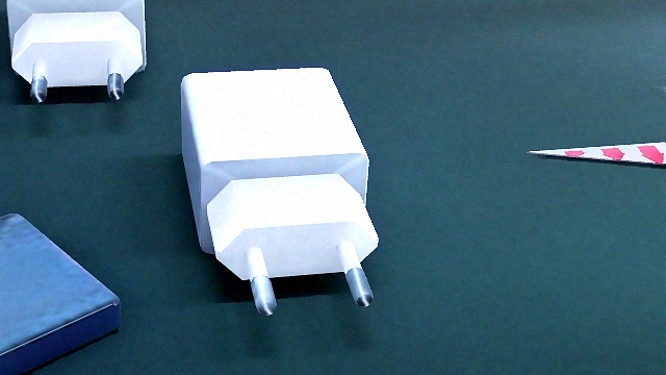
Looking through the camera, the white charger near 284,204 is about 9.5in away.
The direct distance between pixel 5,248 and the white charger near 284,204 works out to 2.4in.
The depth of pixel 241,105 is 10.4in.
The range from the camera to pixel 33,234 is 9.7in.
